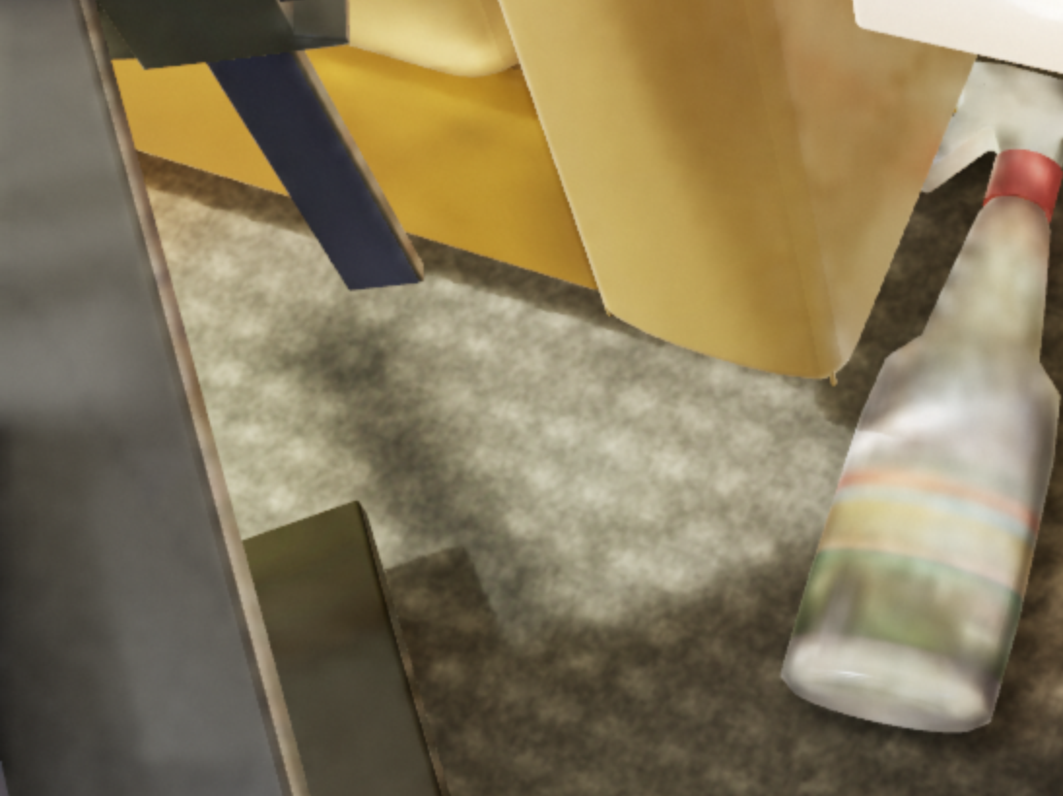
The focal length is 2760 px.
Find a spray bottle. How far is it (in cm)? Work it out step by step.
Location: (949, 494)
Edges: (878, 375), (1056, 426)
Apparent span = √((1056 − 878)² + (426 − 375)²) = 185 px
Real span ≈ 8.1 cm
Depth = focal length × real span / apparent span = 2760 × 8.1 / 185 = 120.8 cm
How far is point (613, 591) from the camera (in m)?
1.230
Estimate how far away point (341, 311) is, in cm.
130.1
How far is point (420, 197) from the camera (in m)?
1.122
